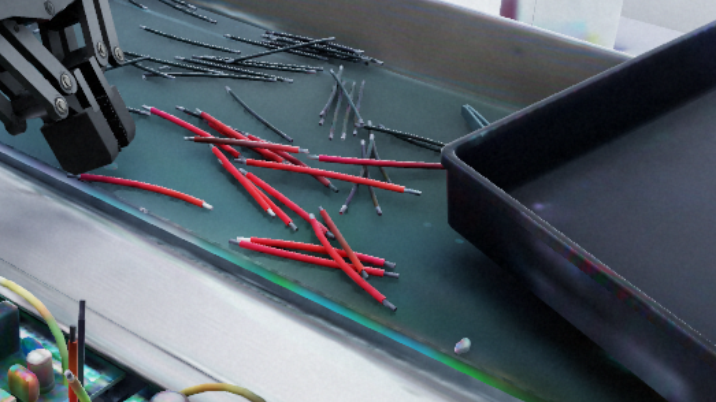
Q: Between the loose black wires at (359, 55) and the red wire at (112, 181), what's the distance? No need to be exact. Say it as you would aloud.
A: fifteen centimetres
Q: depth of the red wire at (112, 181)
No need to be exact. Say it as you would aloud.
A: thirty-four centimetres
Q: Distance of the point at (129, 257) relative to the point at (7, 32)? No need to be exact. Say it as you would aloud.
A: eight centimetres
